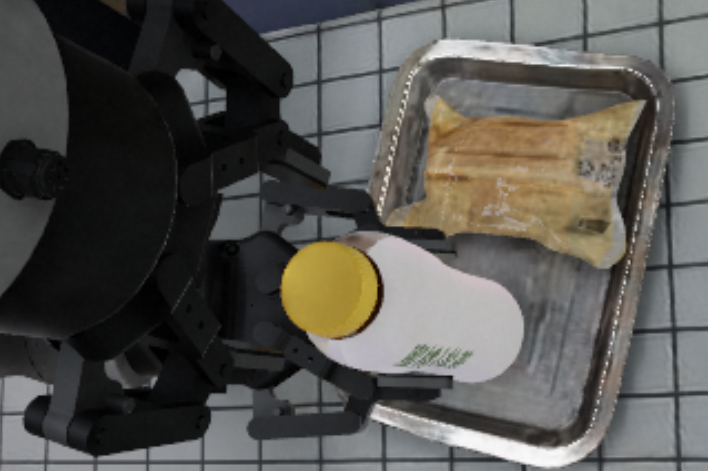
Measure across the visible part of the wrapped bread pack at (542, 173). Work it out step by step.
Actual size ≈ 12.1 cm
Endpoints: (426, 158), (618, 184)
Apparent size = sqrt((618 - 426)^2 + (184 - 158)^2) = 194 px
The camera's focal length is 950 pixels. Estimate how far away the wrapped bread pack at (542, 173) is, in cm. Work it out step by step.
Distance = focal length * actual size / apparent size = 950 * 12.1 / 194 = 59.3 cm
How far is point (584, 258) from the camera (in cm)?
56.8
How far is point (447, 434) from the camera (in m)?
0.595
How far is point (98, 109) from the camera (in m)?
0.212
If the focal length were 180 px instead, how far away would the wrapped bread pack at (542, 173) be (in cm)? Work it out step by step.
Distance = focal length * actual size / apparent size = 180 * 12.1 / 194 = 11.2 cm
